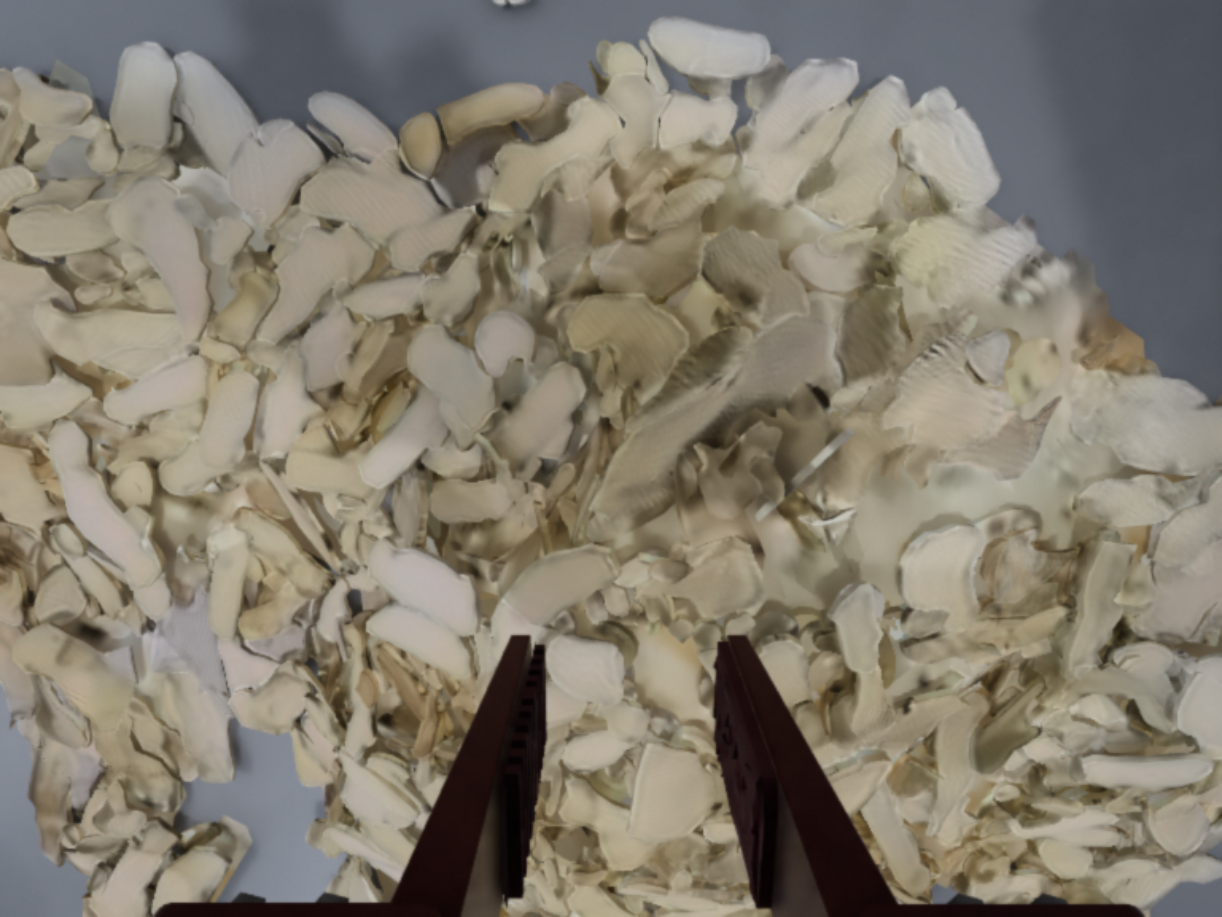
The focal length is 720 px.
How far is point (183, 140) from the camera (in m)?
0.270
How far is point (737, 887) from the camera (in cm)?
28.4
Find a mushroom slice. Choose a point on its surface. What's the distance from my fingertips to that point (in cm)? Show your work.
Where the fingertips would meet: at (628, 688), depth ≈ 14.3 cm
Mushroom slice: at (759, 464), depth ≈ 20.4 cm
Forward = object depth − fingertip depth = 20.4 − 14.3 = 6.1 cm
Right of the fingertips ≈ 3.9 cm
Down from the fingertips ≈ -4.4 cm
Total distance = √(forward² + right² + down²) = √(6.1² + 3.9² + (-4.4)²) = 8.5 cm
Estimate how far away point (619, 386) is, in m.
0.215
